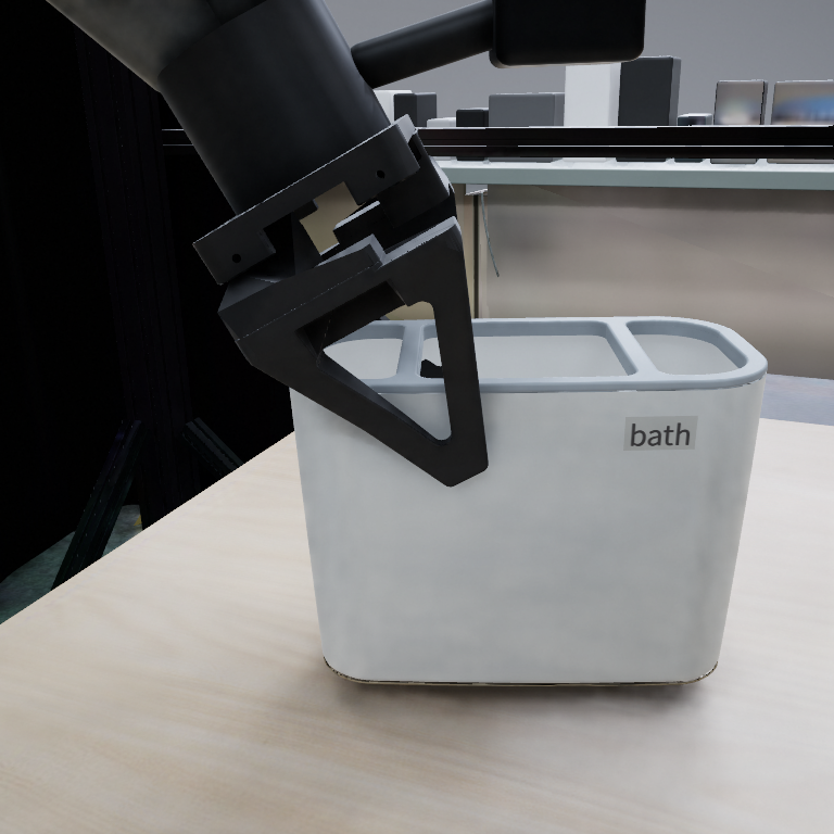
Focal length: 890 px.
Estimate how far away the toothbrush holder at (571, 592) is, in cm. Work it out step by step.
Actual span: about 14.1 cm
Edges: (303, 501), (746, 501)
Apparent span = 746 - 303 = 443 px
Distance = focal length * actual span / apparent span = 890 * 14.1 / 443 = 28.3 cm
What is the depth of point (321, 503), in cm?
28.8
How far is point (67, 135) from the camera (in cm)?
154.5
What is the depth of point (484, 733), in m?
0.306
